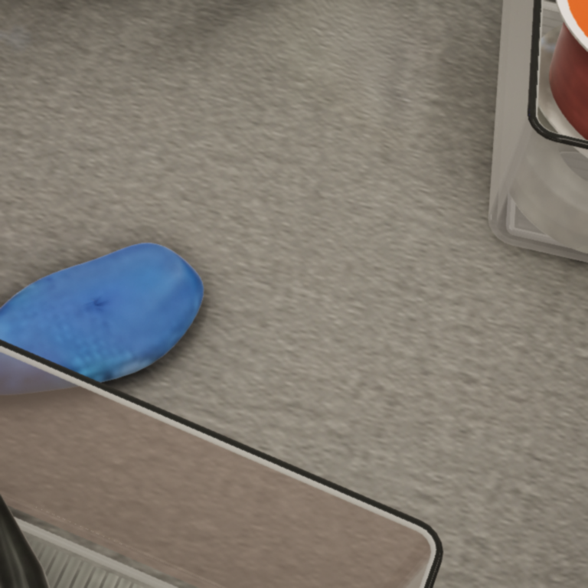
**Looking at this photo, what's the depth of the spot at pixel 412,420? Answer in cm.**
52.9 cm.

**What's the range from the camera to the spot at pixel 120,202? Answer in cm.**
54.7 cm.

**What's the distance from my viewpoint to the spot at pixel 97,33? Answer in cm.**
57.7 cm.

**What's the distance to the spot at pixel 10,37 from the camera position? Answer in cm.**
57.0 cm.

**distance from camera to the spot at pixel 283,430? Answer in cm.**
51.9 cm.

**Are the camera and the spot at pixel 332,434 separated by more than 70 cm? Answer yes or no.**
No.

